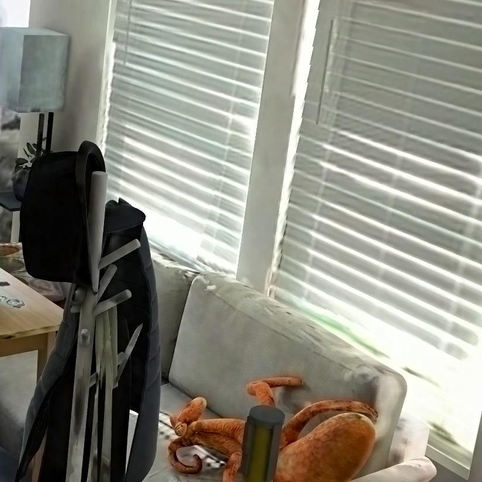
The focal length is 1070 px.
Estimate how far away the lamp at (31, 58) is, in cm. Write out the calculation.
True size: about 36.4 cm
Edges: (28, 112), (34, 27)
Size in the image = sqrt((34 - 28)^2 + (112 - 27)^2) = 85 px
Depth = focal length * true size / size in the image = 1070 * 36.4 / 85 = 458.2 cm
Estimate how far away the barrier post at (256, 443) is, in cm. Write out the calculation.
True size: about 7.3 cm
Edges: (242, 441), (279, 447)
Size in the image = sqrt((279 - 242)^2 + (447 - 441)^2) = 37 px
Depth = focal length * true size / size in the image = 1070 * 7.3 / 37 = 211.1 cm
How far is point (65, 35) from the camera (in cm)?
438.7
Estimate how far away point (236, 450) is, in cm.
293.9
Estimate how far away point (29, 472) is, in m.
2.947
